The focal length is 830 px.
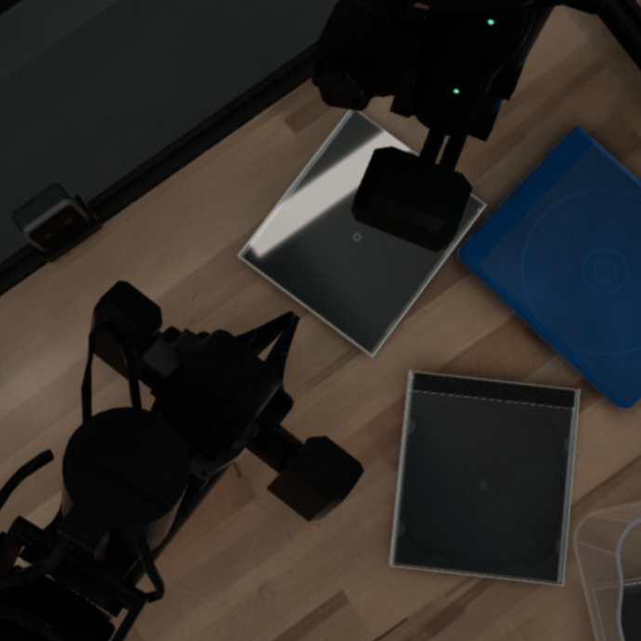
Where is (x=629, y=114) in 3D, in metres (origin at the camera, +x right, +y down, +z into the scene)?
(0.236, -0.158, 0.648)

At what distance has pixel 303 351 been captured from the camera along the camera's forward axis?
0.621 m

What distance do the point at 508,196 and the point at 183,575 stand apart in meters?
0.368

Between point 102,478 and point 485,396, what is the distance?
1.075 feet

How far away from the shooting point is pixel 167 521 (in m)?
0.383

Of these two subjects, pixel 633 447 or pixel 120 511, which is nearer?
pixel 120 511

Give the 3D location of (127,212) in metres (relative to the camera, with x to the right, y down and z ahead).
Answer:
(-0.146, -0.082, 0.628)

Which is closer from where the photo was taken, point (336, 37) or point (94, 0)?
point (336, 37)

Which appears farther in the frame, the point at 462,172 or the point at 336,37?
the point at 462,172

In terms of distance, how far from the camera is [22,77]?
140.3cm

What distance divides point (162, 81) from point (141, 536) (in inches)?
45.84

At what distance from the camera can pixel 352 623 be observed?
1.977ft

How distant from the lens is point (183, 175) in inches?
24.87

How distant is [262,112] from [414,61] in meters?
0.230

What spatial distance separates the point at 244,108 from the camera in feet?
2.100

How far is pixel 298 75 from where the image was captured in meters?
0.640

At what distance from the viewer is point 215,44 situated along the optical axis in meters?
1.420

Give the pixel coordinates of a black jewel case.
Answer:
(457, 439)
